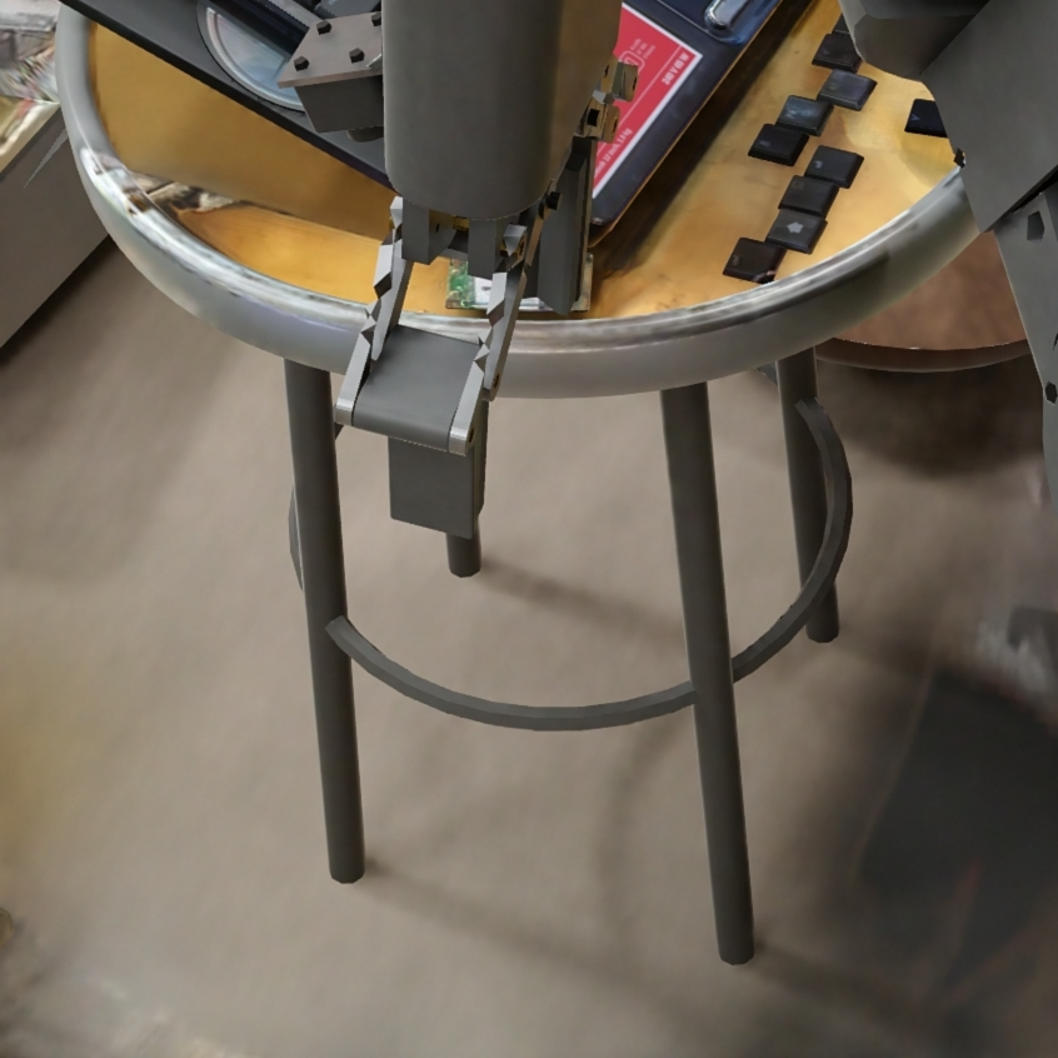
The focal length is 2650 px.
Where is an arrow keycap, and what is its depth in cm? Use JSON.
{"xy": [801, 234], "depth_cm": 92.4}
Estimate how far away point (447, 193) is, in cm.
62.2
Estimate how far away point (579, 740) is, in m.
1.44
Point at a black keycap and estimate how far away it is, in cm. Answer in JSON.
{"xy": [783, 140], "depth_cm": 95.7}
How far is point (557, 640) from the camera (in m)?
1.49
